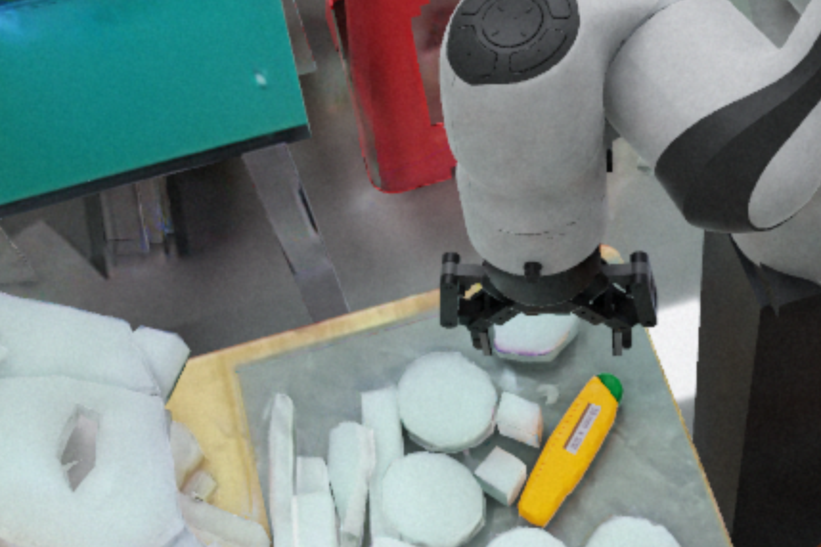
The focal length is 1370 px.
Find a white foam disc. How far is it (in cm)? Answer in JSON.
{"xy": [441, 419], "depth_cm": 113.6}
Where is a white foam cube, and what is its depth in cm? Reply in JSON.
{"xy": [500, 469], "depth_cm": 110.9}
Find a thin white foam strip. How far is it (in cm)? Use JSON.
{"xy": [280, 484], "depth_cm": 109.4}
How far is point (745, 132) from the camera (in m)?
0.693
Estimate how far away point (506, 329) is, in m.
1.188
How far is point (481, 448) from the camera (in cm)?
114.7
